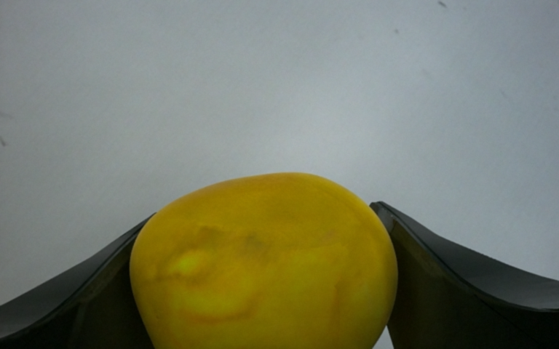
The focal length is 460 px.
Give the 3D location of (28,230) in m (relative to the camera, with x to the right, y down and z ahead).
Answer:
(-0.121, 0.027, 0.221)

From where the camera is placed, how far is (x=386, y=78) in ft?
0.777

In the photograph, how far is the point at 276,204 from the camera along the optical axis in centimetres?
10.5

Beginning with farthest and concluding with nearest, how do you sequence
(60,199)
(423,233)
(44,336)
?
(60,199)
(423,233)
(44,336)

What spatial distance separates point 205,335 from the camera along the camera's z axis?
0.293 ft

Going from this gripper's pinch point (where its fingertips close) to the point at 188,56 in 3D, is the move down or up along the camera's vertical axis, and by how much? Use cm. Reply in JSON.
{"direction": "up", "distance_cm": 7.0}

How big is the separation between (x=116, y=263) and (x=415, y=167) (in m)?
0.161

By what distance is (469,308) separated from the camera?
3.06 inches

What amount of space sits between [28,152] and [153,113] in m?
0.065

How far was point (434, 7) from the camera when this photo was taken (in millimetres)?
246

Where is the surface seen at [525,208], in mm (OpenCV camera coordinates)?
(119, 16, 221)

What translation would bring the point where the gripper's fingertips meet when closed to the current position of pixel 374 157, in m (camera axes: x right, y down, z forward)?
(0.051, -0.016, 0.086)

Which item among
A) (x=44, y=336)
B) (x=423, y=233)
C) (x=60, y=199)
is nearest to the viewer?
(x=44, y=336)

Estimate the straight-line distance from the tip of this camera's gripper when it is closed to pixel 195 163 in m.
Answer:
0.095

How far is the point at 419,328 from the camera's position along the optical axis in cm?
10.5

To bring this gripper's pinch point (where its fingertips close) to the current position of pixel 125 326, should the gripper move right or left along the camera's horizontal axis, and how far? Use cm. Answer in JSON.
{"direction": "left", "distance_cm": 3.2}

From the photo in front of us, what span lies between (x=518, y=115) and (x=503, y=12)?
59mm

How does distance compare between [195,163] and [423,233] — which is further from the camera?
[195,163]

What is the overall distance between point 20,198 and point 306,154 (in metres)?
0.142

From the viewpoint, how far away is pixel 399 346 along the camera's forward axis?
0.121 m

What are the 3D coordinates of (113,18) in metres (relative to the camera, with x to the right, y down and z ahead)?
(-0.090, -0.084, 0.246)

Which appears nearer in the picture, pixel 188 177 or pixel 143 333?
pixel 143 333

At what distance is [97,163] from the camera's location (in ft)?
0.748

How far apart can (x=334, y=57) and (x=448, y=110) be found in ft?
0.212

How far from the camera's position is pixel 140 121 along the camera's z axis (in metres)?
0.233

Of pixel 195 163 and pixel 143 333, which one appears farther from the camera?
pixel 195 163
